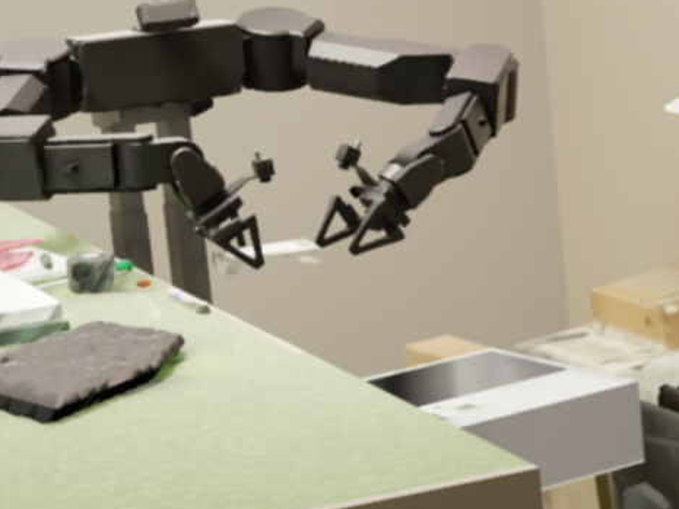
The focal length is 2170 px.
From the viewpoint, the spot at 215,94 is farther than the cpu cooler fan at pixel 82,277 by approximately 0.50 meters.
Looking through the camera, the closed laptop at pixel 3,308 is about 2.71 meters away.
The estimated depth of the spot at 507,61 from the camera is 3.36 meters.
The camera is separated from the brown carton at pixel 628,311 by 4.28 meters.
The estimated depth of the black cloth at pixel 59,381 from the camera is 2.33 meters.
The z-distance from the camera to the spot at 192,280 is 3.62 meters.
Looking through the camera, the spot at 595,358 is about 4.22 meters away.
